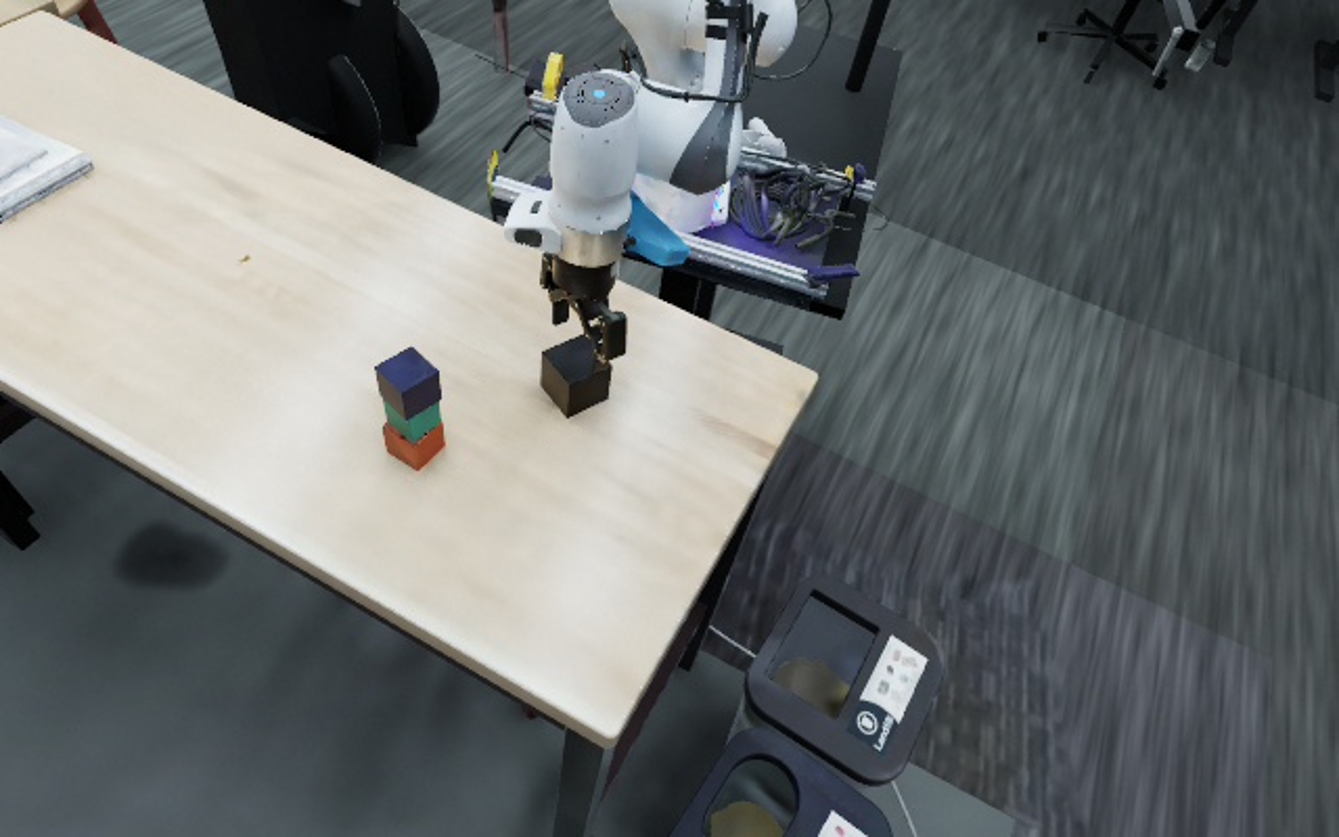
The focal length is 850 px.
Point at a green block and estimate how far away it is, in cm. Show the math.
Location: (409, 432)
Edges: (387, 420), (441, 422)
Size in the image = sqrt((441 - 387)^2 + (422 - 420)^2) = 54 px
Actual size: about 6.0 cm
Distance from the camera = focal length * actual size / size in the image = 850 * 6.0 / 54 = 94.4 cm
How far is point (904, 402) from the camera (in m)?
2.57
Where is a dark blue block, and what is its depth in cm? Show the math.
Location: (398, 383)
Edges: (392, 356), (425, 409)
Size in the image = sqrt((425 - 392)^2 + (409 - 356)^2) = 62 px
Actual size: about 6.9 cm
Distance from the camera = focal length * actual size / size in the image = 850 * 6.9 / 62 = 94.6 cm
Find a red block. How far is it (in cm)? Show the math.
Location: (400, 448)
Edges: (385, 447), (445, 445)
Size in the image = sqrt((445 - 385)^2 + (447 - 445)^2) = 60 px
Actual size: about 7.0 cm
Distance from the camera = focal length * actual size / size in the image = 850 * 7.0 / 60 = 99.2 cm
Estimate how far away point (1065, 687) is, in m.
2.05
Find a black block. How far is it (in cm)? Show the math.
Location: (568, 365)
Edges: (560, 343), (591, 406)
Size in the image = sqrt((591 - 560)^2 + (406 - 343)^2) = 70 px
Actual size: about 9.2 cm
Distance from the camera = focal length * actual size / size in the image = 850 * 9.2 / 70 = 111.7 cm
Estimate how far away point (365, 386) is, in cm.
109.3
